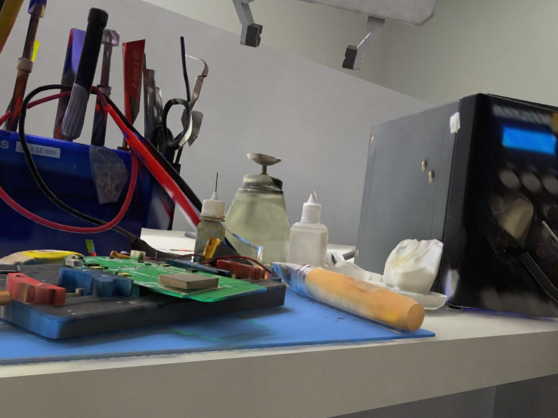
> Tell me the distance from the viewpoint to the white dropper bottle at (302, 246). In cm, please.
45.1 centimetres
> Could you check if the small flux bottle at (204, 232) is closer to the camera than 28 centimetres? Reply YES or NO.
NO
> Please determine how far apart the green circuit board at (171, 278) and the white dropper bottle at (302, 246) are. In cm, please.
22.5 centimetres
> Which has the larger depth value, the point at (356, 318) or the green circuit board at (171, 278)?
The point at (356, 318)
